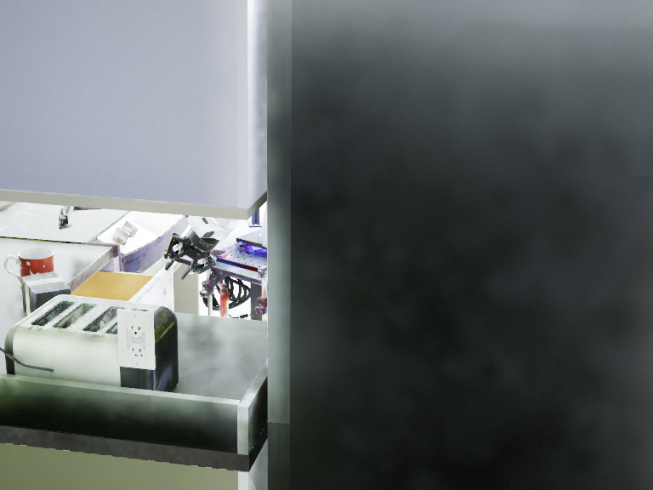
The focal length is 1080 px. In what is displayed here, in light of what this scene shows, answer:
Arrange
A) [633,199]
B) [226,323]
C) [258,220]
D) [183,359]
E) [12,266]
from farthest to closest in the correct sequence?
[258,220], [12,266], [226,323], [183,359], [633,199]

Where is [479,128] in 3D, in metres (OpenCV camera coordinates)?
(0.254, -0.193, 1.805)

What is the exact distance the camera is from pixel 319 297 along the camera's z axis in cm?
195.2

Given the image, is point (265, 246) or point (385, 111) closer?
point (385, 111)

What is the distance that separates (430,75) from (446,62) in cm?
3.4

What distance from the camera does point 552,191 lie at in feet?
5.95

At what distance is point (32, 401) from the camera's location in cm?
209.5

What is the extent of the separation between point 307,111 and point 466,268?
386 millimetres

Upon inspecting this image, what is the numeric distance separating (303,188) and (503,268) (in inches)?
14.76

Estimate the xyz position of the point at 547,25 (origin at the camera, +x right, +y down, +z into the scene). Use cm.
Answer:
(35.5, -35.0, 173.4)

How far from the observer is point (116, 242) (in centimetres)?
327.7

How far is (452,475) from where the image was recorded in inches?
79.06

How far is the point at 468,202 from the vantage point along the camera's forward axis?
72.70 inches

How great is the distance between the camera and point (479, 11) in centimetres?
174.8

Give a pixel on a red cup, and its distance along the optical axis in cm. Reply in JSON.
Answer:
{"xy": [41, 264], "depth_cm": 281.0}

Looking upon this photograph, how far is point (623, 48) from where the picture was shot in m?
1.72

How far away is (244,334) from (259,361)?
6.43 inches

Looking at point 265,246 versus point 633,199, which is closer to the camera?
point 633,199
